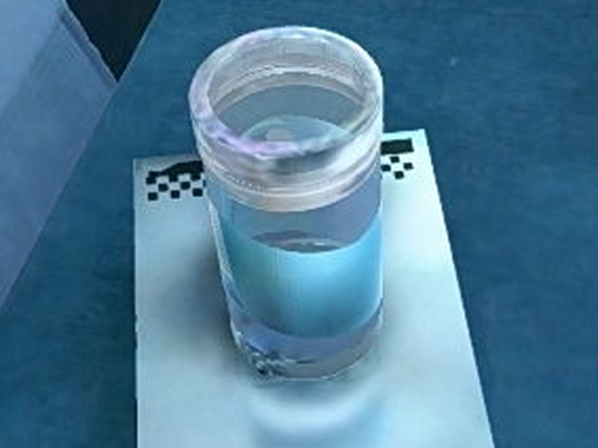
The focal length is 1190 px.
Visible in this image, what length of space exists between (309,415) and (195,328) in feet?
0.18

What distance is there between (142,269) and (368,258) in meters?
0.11

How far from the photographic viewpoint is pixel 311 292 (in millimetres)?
372

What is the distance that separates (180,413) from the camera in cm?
40.6

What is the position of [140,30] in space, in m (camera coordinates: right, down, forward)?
(-0.122, -0.148, 0.941)

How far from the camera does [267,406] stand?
0.41 meters

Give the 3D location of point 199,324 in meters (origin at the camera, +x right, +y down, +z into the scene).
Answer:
(-0.036, 0.036, 0.431)

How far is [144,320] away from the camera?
434 mm

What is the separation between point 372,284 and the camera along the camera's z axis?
39.1 cm

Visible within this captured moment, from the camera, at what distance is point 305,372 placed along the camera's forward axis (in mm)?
405

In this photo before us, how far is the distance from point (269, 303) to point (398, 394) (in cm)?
6.1

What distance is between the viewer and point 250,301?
38.4cm

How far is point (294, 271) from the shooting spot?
1.194 feet
